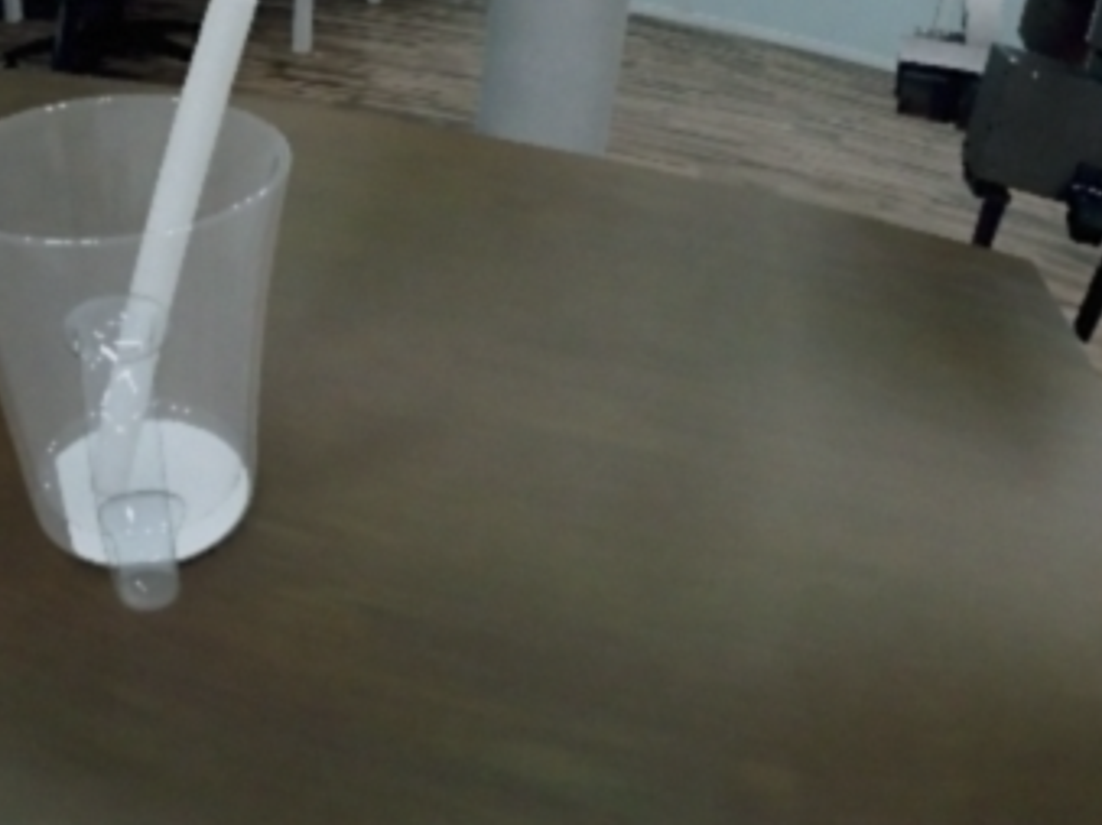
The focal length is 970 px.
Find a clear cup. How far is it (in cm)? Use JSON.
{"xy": [173, 332], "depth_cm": 19.7}
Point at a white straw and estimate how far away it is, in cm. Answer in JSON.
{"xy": [186, 141], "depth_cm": 22.7}
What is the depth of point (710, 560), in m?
0.264
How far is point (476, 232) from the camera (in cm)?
41.6
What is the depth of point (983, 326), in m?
0.398
